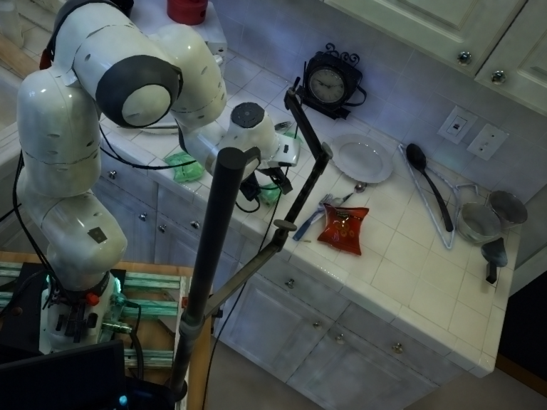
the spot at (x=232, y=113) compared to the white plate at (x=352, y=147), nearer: the spot at (x=232, y=113)
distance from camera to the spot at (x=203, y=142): 1.0 m
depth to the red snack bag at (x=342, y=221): 1.2 m
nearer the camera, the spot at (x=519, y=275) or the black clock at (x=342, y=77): the black clock at (x=342, y=77)
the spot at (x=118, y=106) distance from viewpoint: 0.6 m
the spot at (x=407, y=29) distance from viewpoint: 1.0 m
